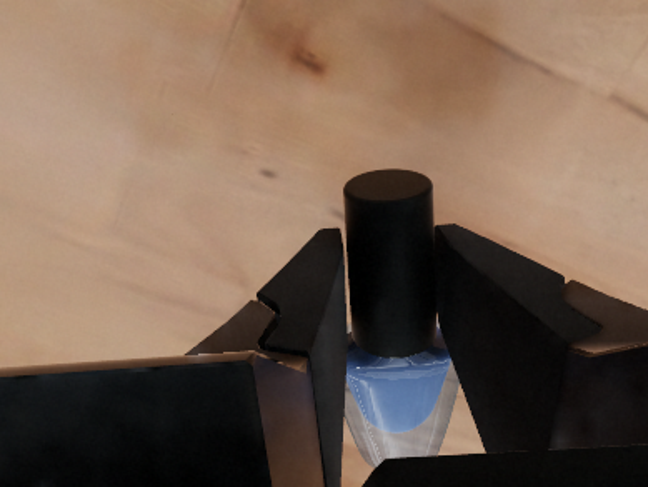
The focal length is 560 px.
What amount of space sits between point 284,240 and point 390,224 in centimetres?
7.7

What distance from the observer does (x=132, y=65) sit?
138 mm

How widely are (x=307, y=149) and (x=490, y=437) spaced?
0.09m

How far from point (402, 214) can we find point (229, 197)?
0.257ft

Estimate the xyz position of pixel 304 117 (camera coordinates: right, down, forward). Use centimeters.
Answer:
(-0.5, -3.3, 14.7)

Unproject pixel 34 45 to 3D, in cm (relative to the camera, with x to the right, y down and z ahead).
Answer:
(-7.1, -4.9, 13.4)

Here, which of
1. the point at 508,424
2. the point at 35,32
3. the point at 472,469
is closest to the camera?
the point at 472,469

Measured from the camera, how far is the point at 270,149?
0.493 feet

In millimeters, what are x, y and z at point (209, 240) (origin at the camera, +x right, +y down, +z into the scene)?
(-34, -1, 162)

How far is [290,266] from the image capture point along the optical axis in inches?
3.43

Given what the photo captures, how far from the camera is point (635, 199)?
16.5 cm

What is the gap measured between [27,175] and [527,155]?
13.7 cm

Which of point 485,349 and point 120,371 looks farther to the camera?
point 485,349

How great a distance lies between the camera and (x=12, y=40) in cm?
13.3

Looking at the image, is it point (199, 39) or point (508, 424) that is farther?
point (199, 39)

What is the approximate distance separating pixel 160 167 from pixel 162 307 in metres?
0.04

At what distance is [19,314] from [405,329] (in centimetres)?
12.8

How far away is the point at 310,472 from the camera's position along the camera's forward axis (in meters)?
0.06

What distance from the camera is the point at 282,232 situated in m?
0.16

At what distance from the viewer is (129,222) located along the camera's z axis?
157mm

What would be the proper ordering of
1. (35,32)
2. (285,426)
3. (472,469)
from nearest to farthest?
(472,469)
(285,426)
(35,32)

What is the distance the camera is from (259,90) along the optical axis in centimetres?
14.3

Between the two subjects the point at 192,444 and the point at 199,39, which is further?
the point at 199,39
